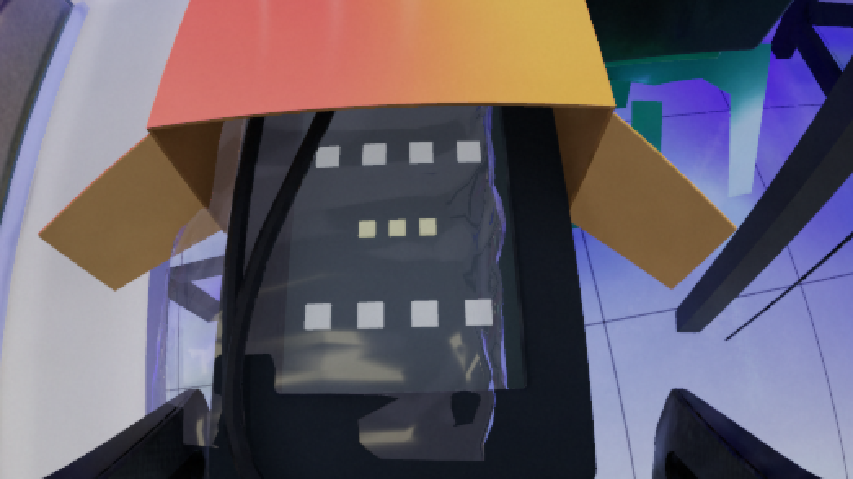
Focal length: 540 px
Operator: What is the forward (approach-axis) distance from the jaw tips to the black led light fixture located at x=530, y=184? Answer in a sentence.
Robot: In the pointing direction, the distance still to close between the jaws and the black led light fixture located at x=530, y=184 is 2.9 cm.
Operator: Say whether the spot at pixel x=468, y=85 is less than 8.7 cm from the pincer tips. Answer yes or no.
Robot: Yes
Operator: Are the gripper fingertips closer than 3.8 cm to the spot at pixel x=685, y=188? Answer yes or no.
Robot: No
